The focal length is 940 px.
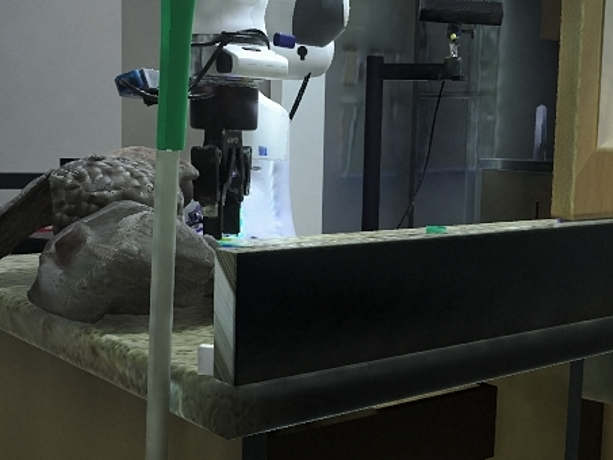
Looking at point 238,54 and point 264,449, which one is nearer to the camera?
point 264,449

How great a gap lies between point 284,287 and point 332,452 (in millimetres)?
179

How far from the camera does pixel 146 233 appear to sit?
2.271 feet

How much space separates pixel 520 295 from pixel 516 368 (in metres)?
0.05

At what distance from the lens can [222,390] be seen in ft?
1.76

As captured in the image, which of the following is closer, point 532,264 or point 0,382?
point 532,264

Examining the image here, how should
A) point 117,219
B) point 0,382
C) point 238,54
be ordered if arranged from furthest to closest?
point 238,54 → point 0,382 → point 117,219

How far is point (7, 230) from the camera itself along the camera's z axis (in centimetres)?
83.5

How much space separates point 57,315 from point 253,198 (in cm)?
87.5

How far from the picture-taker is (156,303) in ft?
1.81

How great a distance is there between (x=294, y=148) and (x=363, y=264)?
190.5 cm

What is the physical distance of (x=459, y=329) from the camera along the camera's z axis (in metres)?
0.65

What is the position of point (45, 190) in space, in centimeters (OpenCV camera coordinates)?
(-23.2, -3.5, 84.6)

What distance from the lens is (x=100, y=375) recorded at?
0.65m

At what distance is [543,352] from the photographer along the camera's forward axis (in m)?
0.70

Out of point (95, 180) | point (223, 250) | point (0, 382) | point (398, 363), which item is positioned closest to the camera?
point (223, 250)

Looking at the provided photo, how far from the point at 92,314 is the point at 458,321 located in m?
0.26

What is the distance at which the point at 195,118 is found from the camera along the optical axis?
1043 mm

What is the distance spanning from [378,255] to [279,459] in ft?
0.54

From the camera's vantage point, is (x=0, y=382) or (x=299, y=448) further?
(x=0, y=382)

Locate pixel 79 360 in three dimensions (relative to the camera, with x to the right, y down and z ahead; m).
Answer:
(-0.162, 0.093, 0.678)

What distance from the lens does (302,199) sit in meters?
2.51

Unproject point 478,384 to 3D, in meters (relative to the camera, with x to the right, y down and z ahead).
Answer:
(0.145, 0.131, 0.784)
